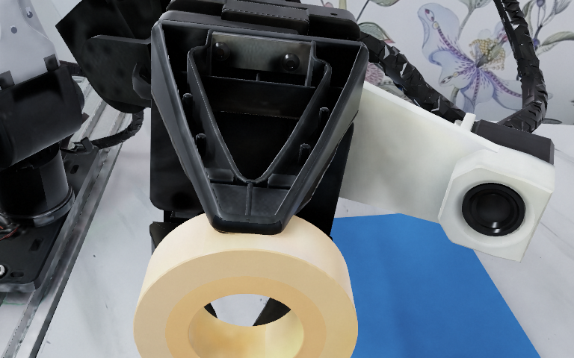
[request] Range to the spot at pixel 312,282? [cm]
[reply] Approximately 11.8 centimeters.
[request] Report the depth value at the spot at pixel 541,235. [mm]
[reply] Approximately 565 millimeters.
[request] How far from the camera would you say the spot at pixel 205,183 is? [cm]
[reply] Approximately 12.4 centimeters.
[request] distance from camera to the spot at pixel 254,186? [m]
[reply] Approximately 0.126 meters.
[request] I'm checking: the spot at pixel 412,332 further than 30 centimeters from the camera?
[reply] Yes.
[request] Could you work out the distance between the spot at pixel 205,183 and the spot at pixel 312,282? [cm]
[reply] Approximately 3.2 centimeters.
